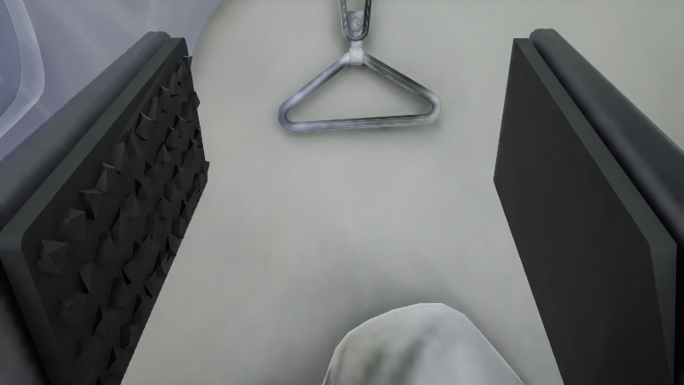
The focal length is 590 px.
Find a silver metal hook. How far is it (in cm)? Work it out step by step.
Pixel: (351, 30)
Edges: (353, 10), (360, 128)
Apparent size = sqrt((360 - 353)^2 + (128 - 10)^2) = 118 px
True size ≈ 3.3 cm
Depth = focal length * true size / apparent size = 590 * 3.3 / 118 = 16.5 cm
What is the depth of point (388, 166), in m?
0.179
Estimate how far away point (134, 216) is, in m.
0.065
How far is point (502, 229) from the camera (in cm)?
18.1
